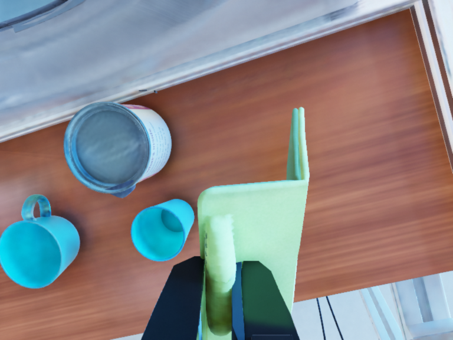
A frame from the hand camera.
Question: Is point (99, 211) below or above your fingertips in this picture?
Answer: above

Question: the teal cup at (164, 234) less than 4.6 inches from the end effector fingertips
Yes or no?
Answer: no

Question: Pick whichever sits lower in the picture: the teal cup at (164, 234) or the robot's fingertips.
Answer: the robot's fingertips

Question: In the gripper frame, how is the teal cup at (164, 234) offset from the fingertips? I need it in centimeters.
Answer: left 4.9, down 10.1, forward 14.9

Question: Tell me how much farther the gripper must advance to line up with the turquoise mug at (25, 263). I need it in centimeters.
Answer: 14.2

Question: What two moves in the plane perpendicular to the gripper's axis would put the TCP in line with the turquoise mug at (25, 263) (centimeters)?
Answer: left 16.8, down 12.7

